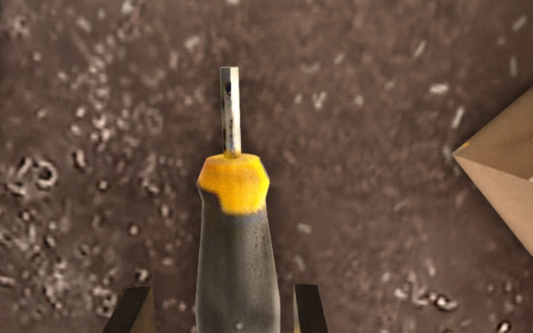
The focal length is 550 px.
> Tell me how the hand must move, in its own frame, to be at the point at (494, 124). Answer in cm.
Right 8.2 cm, up 5.3 cm, forward 1.9 cm.
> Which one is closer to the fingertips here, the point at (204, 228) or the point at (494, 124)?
The point at (204, 228).
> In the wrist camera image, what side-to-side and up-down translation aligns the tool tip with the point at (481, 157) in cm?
Right 7.3 cm, up 4.6 cm.
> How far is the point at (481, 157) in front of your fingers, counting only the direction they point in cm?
0.6 cm.
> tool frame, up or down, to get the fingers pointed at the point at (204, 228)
Up.
